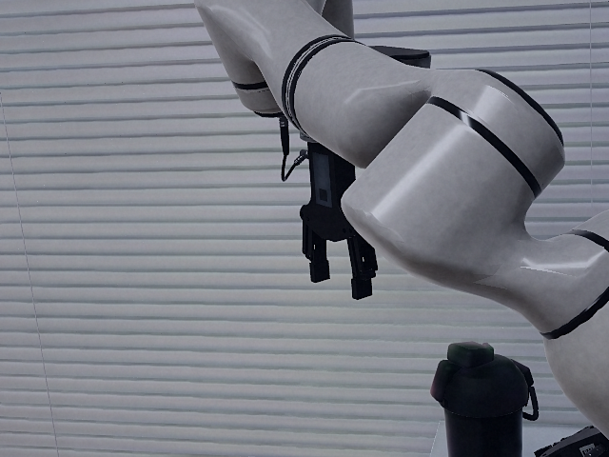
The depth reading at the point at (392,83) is 640 millimetres.
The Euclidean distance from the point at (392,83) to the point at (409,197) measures 101 millimetres.
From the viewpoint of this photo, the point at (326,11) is 961 millimetres away.
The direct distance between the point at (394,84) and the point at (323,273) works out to 466 millimetres.
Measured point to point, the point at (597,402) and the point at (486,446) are 529 millimetres apart.
